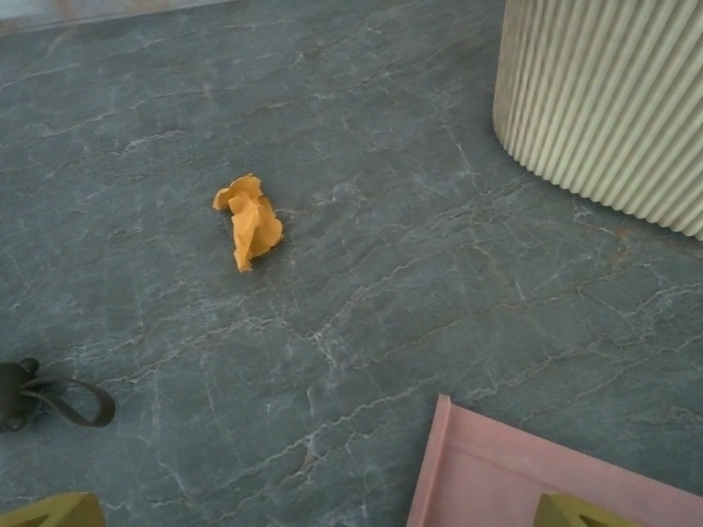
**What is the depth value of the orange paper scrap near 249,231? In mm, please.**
205 millimeters.

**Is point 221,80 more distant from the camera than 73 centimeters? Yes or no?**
No.

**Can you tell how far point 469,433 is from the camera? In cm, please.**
16.9 centimeters.

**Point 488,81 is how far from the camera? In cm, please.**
27.2 centimeters.

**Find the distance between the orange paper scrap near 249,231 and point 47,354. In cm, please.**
11.3 centimeters.

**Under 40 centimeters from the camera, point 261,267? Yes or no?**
Yes.

